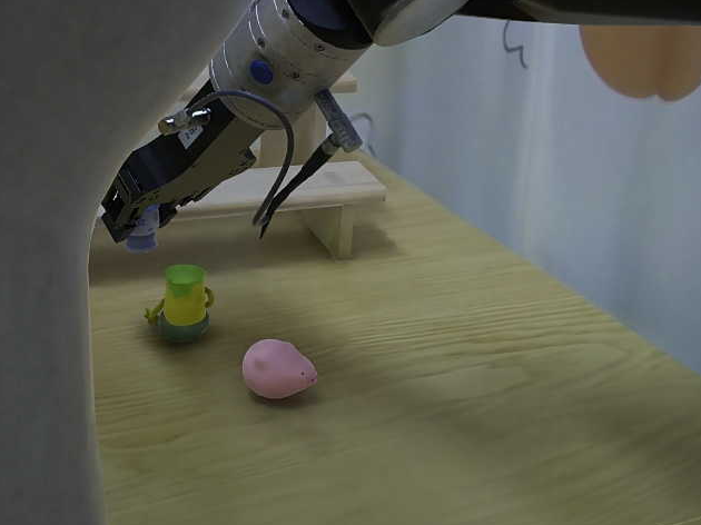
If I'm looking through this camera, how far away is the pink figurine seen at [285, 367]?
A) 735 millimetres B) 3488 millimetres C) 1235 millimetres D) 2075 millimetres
A)

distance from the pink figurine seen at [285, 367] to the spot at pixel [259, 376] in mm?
15 millimetres

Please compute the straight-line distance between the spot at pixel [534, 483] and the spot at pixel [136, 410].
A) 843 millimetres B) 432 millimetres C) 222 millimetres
C)

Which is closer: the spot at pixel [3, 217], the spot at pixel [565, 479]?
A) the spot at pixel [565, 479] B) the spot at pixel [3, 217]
B)

